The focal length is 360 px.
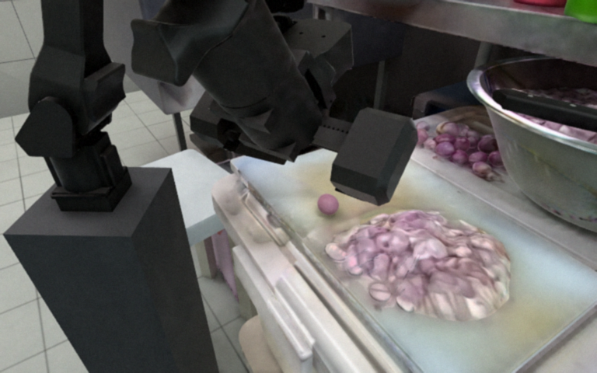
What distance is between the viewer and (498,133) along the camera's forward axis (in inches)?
16.08

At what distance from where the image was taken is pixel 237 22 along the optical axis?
17.3 centimetres

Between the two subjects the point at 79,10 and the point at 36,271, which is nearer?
the point at 79,10

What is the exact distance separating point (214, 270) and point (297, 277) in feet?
2.843

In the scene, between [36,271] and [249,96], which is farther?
[36,271]

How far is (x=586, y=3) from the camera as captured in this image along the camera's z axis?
0.343m

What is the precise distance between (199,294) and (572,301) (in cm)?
54.2

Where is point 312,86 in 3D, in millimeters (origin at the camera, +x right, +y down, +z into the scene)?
(10, -70, 254)

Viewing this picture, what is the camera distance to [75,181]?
0.401m

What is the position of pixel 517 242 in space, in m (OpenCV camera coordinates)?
(0.218, 0.056, 0.362)

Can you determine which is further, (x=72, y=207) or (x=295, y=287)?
(x=72, y=207)

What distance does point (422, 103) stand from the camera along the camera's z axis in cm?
91.2

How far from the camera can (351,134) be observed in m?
0.248

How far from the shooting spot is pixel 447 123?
0.548 m

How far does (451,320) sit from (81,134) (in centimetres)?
38.2

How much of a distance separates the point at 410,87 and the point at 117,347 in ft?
4.226

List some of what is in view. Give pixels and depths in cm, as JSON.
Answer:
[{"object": "purple shallot", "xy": [327, 202], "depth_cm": 38.4}]

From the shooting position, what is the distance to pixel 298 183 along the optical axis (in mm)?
447
